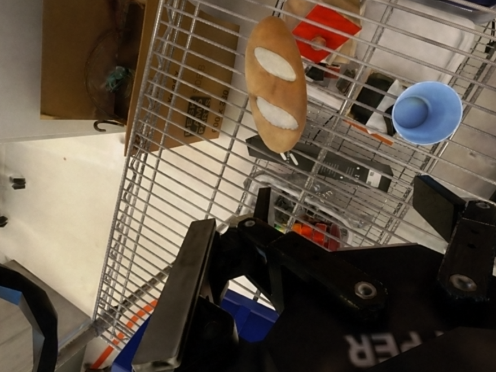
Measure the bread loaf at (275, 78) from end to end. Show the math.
Real size ≈ 13.9 cm
Opposite edges: (265, 17), (287, 151)
Apparent size = √((287 - 265)² + (151 - 17)²) = 136 px
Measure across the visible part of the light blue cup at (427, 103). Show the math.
Real size ≈ 5.0 cm
Opposite edges: (427, 80), (427, 144)
Apparent size = 144 - 80 = 64 px
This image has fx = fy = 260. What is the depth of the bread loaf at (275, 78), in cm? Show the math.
Distance = focal length × real size / apparent size = 260 × 13.9 / 136 = 26.6 cm
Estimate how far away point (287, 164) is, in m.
0.32
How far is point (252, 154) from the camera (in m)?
0.85
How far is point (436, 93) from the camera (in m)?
0.22
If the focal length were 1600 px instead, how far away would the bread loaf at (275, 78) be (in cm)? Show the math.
Distance = focal length × real size / apparent size = 1600 × 13.9 / 136 = 163.5 cm
